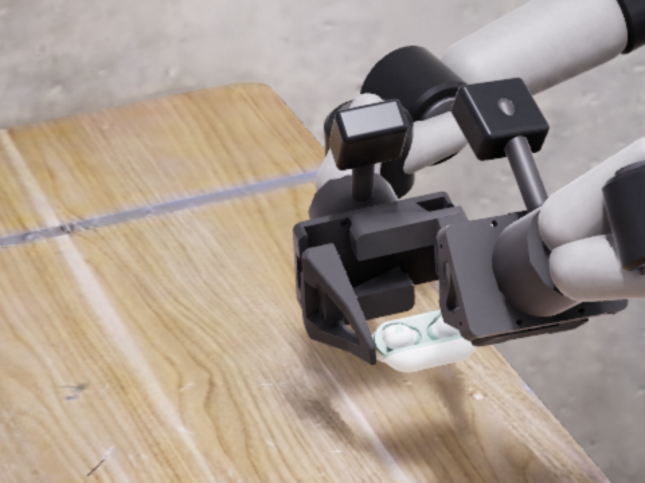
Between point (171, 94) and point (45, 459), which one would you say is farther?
point (171, 94)

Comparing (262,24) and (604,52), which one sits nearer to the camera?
(604,52)

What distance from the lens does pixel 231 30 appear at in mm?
2566

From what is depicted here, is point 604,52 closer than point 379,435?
No

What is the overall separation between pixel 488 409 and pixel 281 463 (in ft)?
0.452

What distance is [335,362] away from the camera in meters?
2.088

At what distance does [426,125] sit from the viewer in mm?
2081

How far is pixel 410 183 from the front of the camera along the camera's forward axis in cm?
208.4

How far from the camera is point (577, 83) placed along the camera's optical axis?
2.671 m

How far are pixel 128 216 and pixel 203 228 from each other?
0.219ft

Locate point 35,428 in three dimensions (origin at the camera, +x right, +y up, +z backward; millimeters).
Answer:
(-183, -119, -2044)

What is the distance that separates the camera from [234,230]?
2.306 meters

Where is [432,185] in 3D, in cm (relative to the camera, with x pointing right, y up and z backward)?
(9.1, 4.6, -266.5)

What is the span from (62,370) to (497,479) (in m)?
0.346

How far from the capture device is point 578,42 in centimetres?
213.2

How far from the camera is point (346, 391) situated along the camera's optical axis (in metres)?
2.048

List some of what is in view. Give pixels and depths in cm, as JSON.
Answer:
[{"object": "white earbud case", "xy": [436, 349], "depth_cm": 189.8}]

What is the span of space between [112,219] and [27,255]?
3.08 inches
